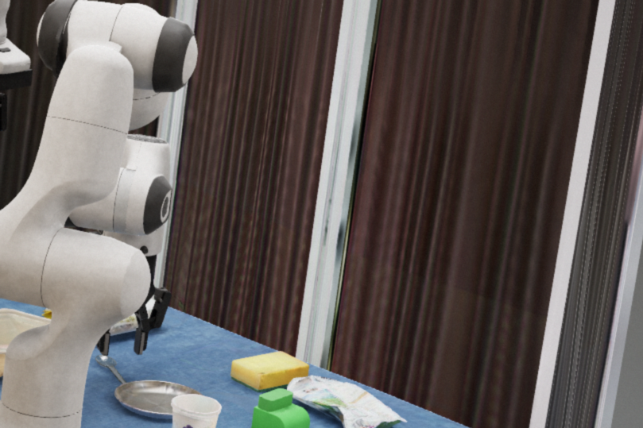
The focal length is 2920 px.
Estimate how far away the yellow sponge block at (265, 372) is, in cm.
460.5
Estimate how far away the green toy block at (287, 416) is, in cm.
456.6
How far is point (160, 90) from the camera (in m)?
3.959
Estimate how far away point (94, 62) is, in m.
3.851
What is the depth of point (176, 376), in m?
4.528
